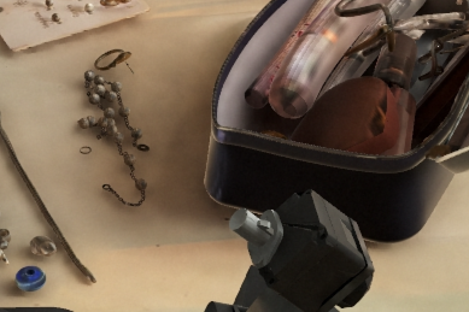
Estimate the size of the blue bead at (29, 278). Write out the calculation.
Physical size: about 1.4 cm
Opposite edges: (14, 278), (45, 278)
Size in pixels = 45 - 14 = 31 px
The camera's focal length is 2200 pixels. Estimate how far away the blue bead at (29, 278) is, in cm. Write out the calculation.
Distance from the camera = focal length * physical size / size in pixels = 2200 * 1.4 / 31 = 99.4 cm
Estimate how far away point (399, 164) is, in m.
1.01
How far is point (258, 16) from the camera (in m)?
1.11
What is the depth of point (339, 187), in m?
1.02
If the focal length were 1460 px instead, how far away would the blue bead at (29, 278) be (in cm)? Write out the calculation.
Distance from the camera = focal length * physical size / size in pixels = 1460 * 1.4 / 31 = 65.9 cm
